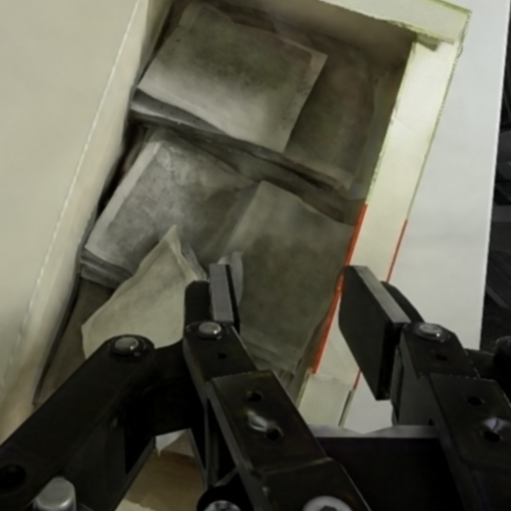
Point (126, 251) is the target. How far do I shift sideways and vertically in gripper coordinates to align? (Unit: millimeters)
60 millimeters to the left / 24 millimeters down
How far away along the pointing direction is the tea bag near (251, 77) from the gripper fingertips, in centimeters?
about 11.7 centimeters
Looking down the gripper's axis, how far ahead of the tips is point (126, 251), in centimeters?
about 9.5 centimeters
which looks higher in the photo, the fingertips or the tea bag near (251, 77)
the tea bag near (251, 77)
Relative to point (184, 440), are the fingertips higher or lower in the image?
higher
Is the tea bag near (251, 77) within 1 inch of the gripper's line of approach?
nope
